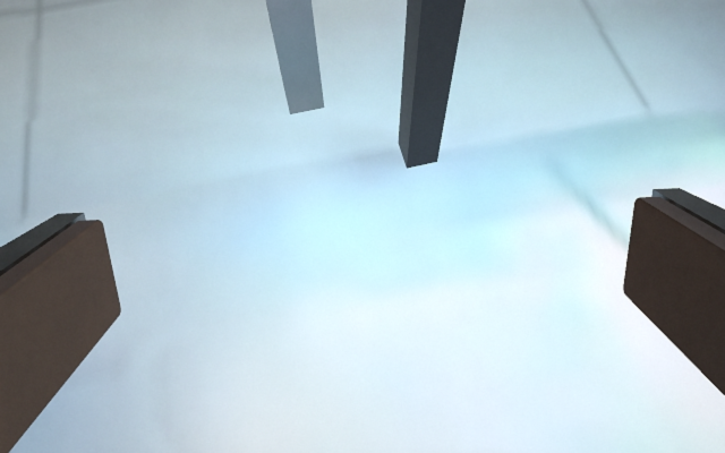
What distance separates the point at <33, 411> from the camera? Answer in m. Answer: 0.061 meters or so.
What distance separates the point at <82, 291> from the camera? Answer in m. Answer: 0.072 meters or so.
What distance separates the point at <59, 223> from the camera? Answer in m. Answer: 0.075 meters or so.
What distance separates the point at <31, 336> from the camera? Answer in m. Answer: 0.061 meters or so.
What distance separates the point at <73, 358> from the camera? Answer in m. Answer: 0.069 meters or so.
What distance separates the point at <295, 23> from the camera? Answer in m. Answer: 0.461 meters or so.
